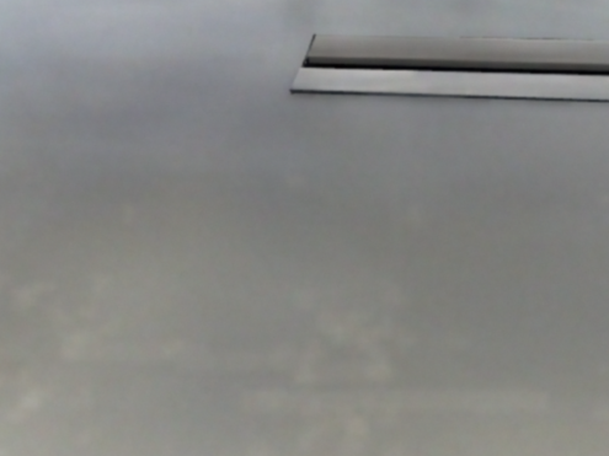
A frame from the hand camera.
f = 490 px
Of the spot at pixel 529,429 and the spot at pixel 10,247, the more distant from the viewpoint is the spot at pixel 10,247.
The estimated depth of the spot at pixel 274,177 from the camera is 44.0 cm.
The straight-line distance between the spot at pixel 529,429 and the spot at pixel 255,221 is 25.0 cm.
The distance between the lens and the spot at pixel 255,221 is 40.3 cm.
